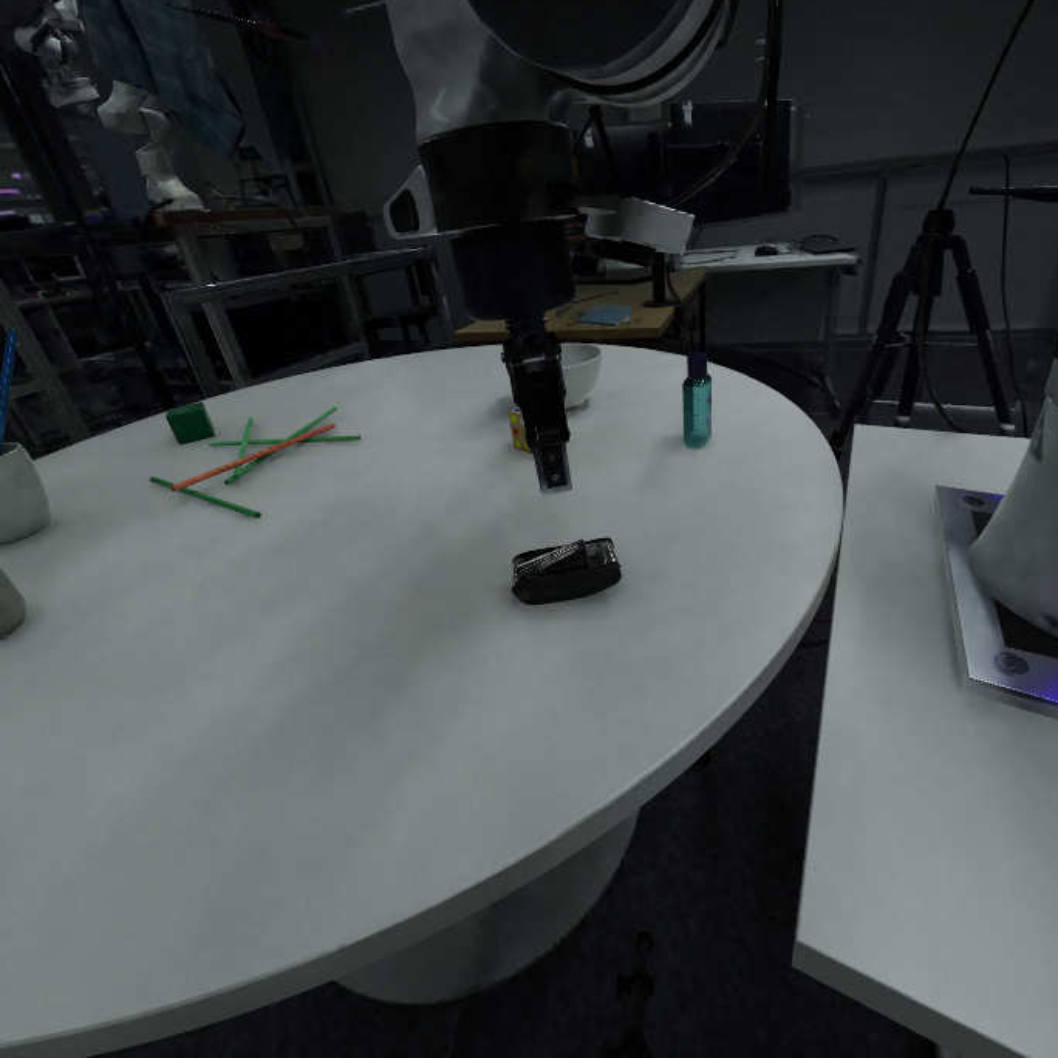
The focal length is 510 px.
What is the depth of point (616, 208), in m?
0.30
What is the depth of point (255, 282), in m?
1.74
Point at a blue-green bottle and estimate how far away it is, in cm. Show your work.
Position in the image: (699, 399)
Edges: (696, 379), (696, 448)
Span in the image = 448 - 379 = 69 px
Physical span ≈ 8.6 cm
Distance from the camera = focal length * physical span / span in the image = 510 * 8.6 / 69 = 63.6 cm
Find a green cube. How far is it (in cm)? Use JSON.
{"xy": [200, 424], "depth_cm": 83.0}
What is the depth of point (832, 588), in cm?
145.2
